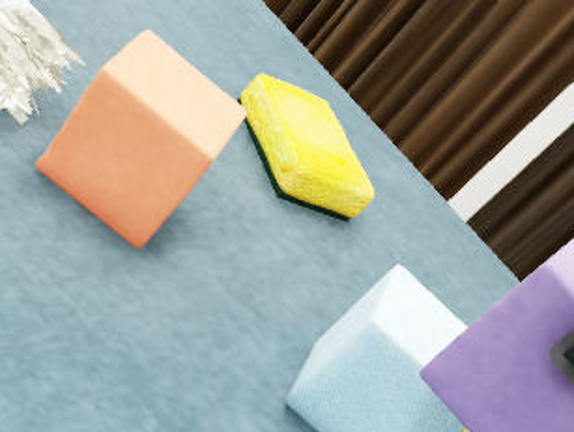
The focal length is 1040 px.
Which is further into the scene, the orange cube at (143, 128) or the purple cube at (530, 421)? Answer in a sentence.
Between the orange cube at (143, 128) and the purple cube at (530, 421), the one lying at greater depth is the orange cube.
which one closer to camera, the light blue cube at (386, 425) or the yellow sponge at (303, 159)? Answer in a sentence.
Comparing the light blue cube at (386, 425) and the yellow sponge at (303, 159), the smaller distance from the camera belongs to the light blue cube.
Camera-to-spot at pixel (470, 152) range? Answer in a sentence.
The camera's distance to the spot at pixel (470, 152) comes out to 119.2 centimeters.
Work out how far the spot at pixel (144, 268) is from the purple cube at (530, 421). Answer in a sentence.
From the spot at pixel (144, 268) to the purple cube at (530, 421) it is 21.8 centimeters.
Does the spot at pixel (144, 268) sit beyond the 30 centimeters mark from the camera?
yes
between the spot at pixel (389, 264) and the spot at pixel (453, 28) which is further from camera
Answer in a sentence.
Looking at the spot at pixel (389, 264) and the spot at pixel (453, 28), the one further back is the spot at pixel (453, 28).
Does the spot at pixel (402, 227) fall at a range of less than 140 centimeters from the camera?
yes
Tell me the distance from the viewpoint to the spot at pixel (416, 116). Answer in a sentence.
The scene depth at the spot at pixel (416, 116) is 122.7 centimeters.
